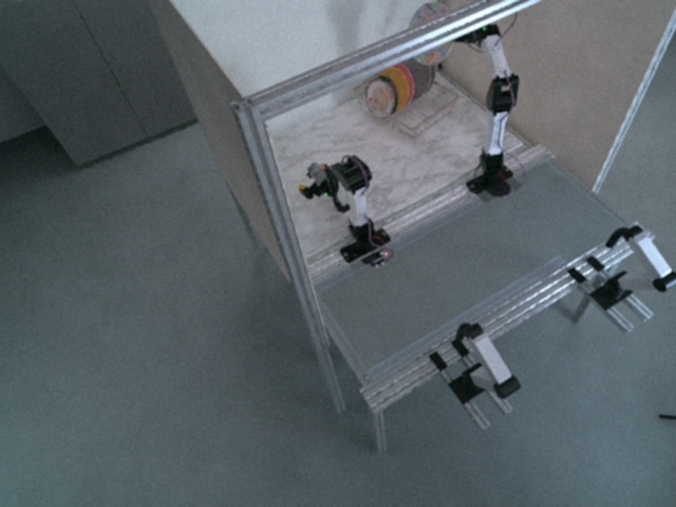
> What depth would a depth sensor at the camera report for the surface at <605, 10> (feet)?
5.2 feet
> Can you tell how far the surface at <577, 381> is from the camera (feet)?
7.6 feet
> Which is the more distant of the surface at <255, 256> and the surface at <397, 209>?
the surface at <255, 256>
